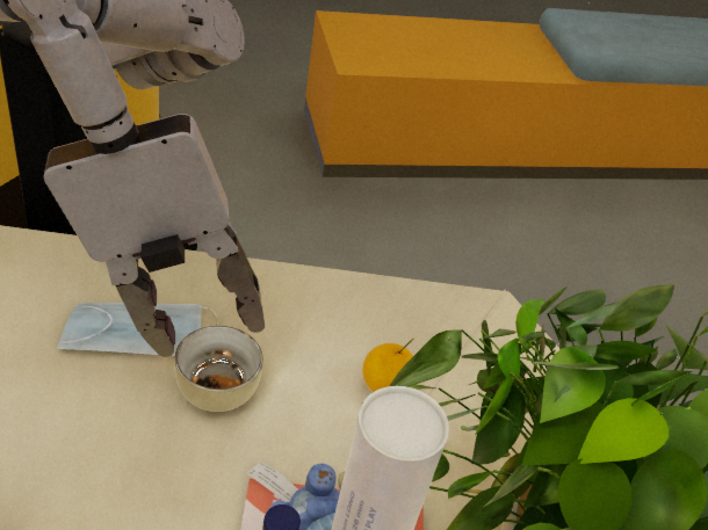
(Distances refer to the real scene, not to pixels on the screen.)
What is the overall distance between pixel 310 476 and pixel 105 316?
412 millimetres

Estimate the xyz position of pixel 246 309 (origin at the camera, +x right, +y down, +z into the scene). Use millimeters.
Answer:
(-127, 52, 968)

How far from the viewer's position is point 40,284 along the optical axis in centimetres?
117.2

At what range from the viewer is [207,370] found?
1.082 metres

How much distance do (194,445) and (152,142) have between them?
402mm

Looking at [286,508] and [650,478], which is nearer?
[650,478]

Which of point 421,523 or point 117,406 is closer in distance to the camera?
point 421,523

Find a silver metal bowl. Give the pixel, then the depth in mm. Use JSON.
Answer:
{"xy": [221, 368], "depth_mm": 1088}

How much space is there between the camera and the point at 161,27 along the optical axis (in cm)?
87.8

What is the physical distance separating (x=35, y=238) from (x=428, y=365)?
709mm

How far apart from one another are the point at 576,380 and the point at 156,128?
468 mm

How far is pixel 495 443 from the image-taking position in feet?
2.516

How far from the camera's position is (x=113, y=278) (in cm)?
90.5

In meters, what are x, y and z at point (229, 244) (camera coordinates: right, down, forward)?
(-0.137, -0.023, 0.899)

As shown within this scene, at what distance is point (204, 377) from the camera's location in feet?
3.519

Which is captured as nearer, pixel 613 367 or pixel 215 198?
pixel 613 367

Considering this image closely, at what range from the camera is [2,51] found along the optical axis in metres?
1.607

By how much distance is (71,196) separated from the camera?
82.5cm
